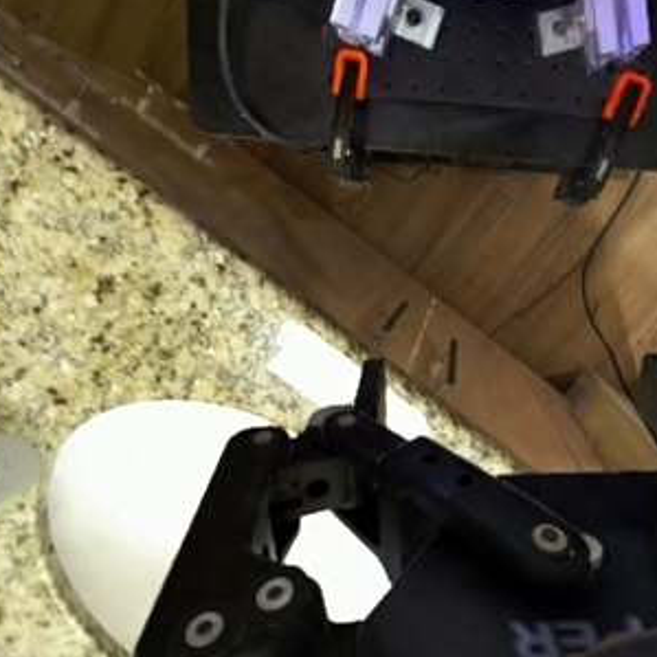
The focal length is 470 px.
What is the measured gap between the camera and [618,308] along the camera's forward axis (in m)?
1.053

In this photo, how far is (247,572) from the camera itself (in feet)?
0.244

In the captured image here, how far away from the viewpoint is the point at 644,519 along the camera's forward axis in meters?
0.071

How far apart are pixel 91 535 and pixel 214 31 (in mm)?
559

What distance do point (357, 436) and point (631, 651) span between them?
0.248 ft

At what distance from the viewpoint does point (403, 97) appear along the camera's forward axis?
0.444 metres

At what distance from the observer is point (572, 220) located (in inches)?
41.35

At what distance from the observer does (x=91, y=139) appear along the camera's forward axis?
1.480 feet

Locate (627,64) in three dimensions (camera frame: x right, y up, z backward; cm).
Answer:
(27.7, 23.7, -37.9)

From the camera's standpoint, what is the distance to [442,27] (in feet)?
1.386

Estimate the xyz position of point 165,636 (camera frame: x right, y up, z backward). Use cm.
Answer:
(-1.9, -4.1, -6.7)

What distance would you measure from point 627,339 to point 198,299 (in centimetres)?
108.4

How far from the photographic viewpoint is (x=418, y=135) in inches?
18.03

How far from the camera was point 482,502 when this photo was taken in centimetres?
7.3

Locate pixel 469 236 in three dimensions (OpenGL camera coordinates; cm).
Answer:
(38.3, 22.7, -113.3)
